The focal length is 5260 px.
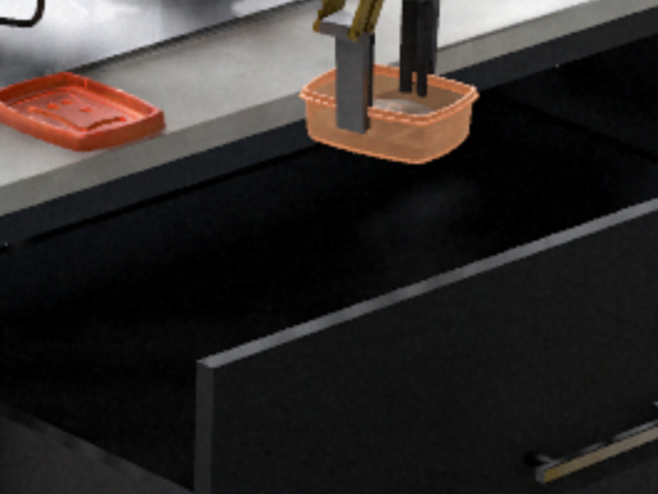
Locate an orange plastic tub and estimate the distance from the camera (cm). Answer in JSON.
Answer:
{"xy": [415, 137], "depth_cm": 348.1}

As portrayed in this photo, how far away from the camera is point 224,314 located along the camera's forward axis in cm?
380.9

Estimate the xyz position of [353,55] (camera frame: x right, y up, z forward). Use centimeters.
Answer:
(1.6, 12.6, 346.8)

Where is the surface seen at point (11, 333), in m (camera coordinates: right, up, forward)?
(-0.227, -0.062, 3.764)

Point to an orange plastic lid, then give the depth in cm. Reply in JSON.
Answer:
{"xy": [53, 110], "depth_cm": 352.7}

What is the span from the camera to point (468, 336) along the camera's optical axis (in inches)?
136.79

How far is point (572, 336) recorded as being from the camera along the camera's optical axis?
3.552 m

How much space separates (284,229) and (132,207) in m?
0.156

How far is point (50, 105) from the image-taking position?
3.536 m

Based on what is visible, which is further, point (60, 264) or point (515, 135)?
point (515, 135)

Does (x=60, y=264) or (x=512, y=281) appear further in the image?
(x=60, y=264)

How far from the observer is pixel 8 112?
138.24 inches

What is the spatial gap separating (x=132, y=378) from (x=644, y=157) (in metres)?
0.493

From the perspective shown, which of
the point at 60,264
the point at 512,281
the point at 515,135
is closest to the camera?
the point at 512,281

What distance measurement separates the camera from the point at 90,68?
11.863 ft

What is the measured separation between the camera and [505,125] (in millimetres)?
4072

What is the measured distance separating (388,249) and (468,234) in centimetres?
6.9

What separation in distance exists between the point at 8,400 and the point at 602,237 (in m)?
0.437

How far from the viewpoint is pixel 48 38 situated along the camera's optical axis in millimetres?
3657
